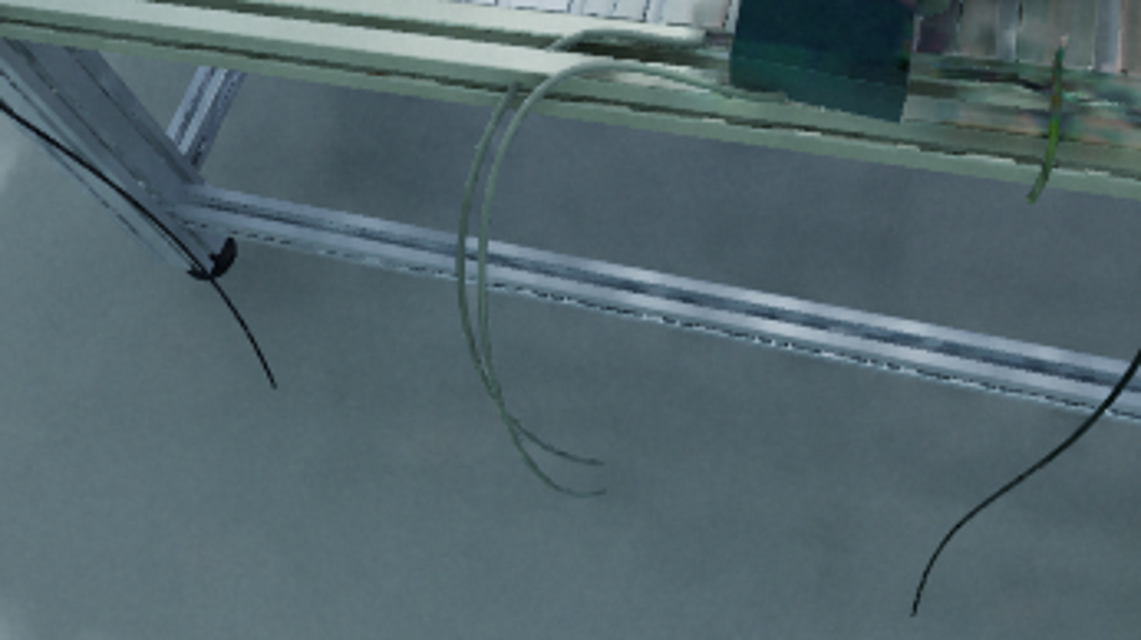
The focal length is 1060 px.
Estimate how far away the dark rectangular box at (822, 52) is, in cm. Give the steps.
Actual size ≈ 8.4 cm
Edges: (732, 43), (909, 62)
Size in the image = sqrt((909 - 732)^2 + (62 - 43)^2) = 178 px
Distance from the camera = focal length * actual size / size in the image = 1060 * 8.4 / 178 = 50.0 cm
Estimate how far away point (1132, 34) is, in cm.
52.9
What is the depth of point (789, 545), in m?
1.138
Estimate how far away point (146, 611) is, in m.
1.266
